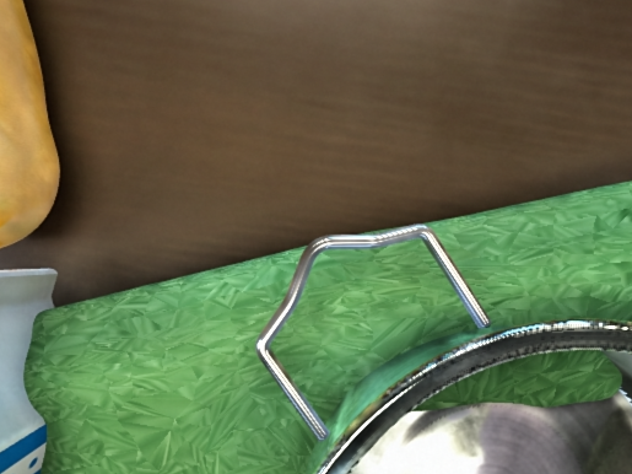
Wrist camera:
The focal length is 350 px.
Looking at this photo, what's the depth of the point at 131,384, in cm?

around 7.2 centimetres

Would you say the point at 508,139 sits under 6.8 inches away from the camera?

yes

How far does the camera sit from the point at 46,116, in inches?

around 3.9 inches

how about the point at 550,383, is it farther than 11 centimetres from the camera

no

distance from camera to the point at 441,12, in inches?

around 4.1 inches

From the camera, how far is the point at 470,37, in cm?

around 10.3 centimetres

